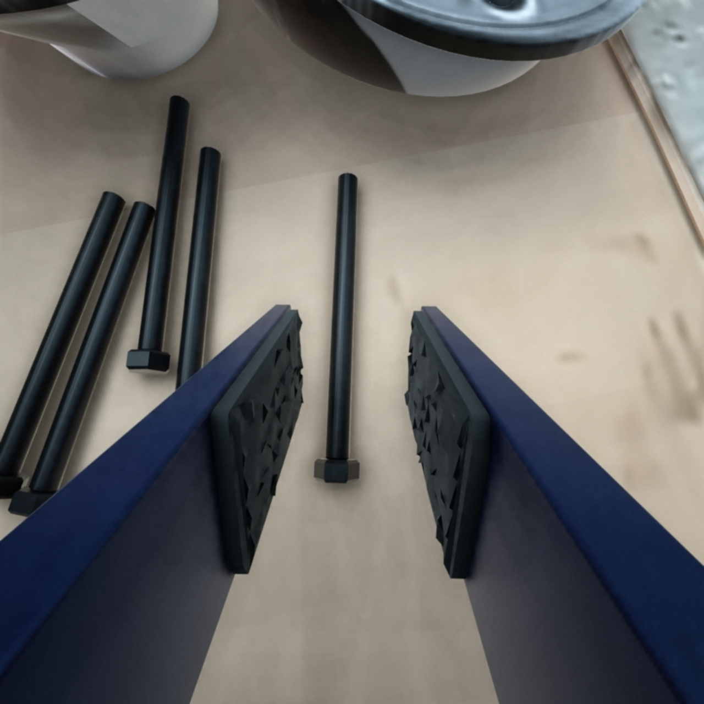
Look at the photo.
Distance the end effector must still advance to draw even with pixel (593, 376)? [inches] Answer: Looks like 0.9 in.
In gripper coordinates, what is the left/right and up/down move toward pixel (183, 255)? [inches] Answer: It's 2.3 in left and 0.8 in up in the gripper's frame.
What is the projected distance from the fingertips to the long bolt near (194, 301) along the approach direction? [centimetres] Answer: 2.5 cm ahead.
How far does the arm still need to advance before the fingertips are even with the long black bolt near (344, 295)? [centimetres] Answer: 2.7 cm more.
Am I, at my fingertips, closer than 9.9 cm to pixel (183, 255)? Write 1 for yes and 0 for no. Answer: 1
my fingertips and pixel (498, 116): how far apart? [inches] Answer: The gap is 4.4 in.
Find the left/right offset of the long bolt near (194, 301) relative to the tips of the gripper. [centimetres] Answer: Probably 5.0 cm left.
